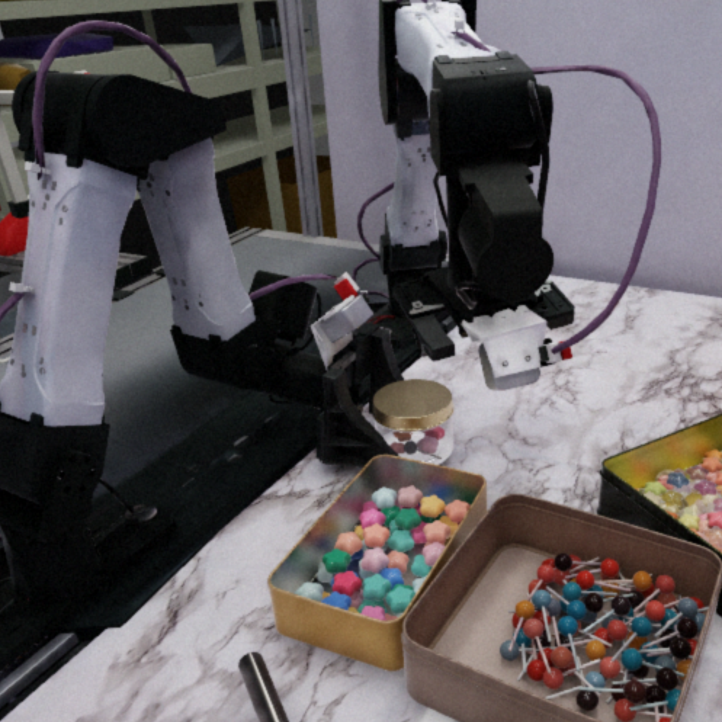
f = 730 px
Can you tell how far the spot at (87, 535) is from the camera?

Depth: 618 mm.

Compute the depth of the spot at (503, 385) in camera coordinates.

That's 574 mm.

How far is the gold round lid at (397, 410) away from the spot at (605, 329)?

Best guess: 424 mm.

